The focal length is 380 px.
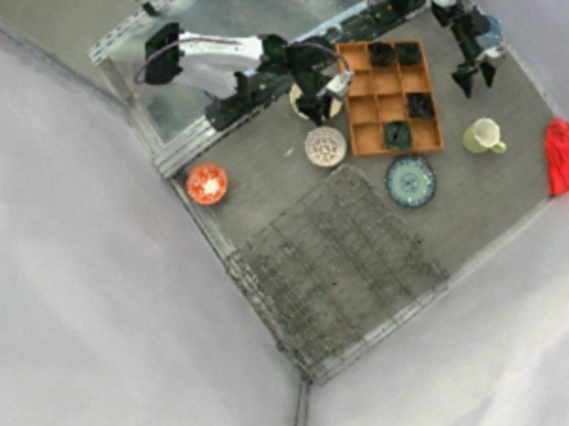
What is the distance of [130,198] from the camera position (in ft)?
2.625

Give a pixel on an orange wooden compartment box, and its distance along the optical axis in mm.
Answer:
[373, 102], 1073 mm

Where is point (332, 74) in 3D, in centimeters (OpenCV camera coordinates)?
(14.4, -42.0, 110.1)

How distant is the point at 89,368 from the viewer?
35.7cm

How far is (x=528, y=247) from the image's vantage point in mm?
853

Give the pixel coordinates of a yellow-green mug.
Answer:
(488,136)

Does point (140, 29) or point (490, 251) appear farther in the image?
point (140, 29)

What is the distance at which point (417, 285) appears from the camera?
103.6cm

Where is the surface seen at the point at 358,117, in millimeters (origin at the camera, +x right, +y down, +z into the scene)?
(215, -279, 1079)

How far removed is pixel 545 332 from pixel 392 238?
1.912 feet

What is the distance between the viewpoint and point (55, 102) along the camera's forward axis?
2.337 ft

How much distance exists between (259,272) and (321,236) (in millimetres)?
204

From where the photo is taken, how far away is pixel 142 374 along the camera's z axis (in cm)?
43.7

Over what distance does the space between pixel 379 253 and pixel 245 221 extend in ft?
1.278

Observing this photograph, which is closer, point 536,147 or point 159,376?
point 159,376

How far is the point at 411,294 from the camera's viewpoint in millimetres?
1023

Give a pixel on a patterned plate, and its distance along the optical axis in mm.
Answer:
(411,178), 1054 mm

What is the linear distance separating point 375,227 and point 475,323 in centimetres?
42.4

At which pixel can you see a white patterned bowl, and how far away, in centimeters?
(319,149), 107.4 centimeters

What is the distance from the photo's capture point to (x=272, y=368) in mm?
914

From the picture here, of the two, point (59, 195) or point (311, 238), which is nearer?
point (59, 195)
